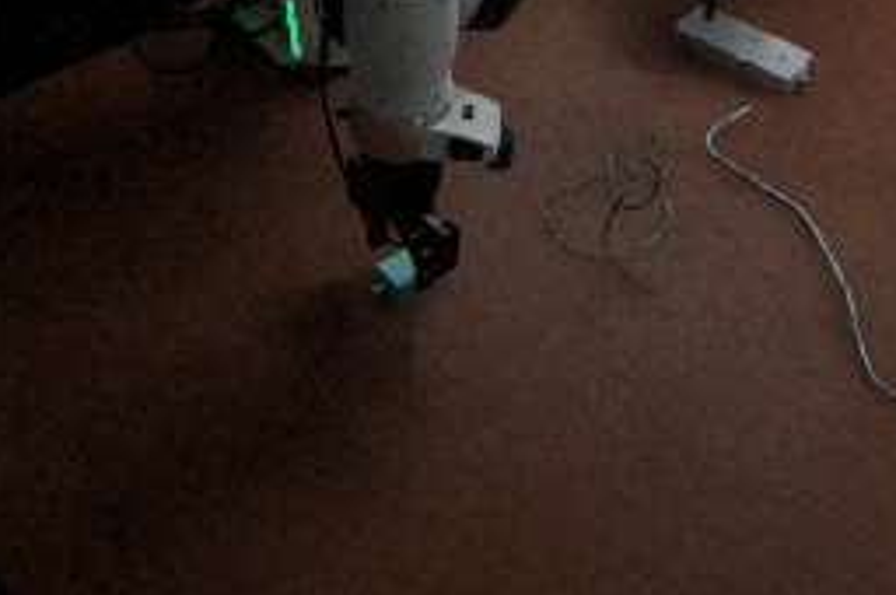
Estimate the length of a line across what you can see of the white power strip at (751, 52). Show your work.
True size ≈ 20.2 cm
Opposite edges: (682, 17), (807, 80)
Size in pixels = √((807 - 682)² + (80 - 17)²) = 140 px
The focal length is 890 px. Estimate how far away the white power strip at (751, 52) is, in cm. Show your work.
Distance from the camera = focal length · true size / size in pixels = 890 · 20.2 / 140 = 128.4 cm
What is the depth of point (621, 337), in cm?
91.2
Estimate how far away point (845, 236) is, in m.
1.056
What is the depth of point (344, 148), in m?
1.050
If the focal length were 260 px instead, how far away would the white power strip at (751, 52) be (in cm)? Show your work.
Distance from the camera = focal length · true size / size in pixels = 260 · 20.2 / 140 = 37.5 cm
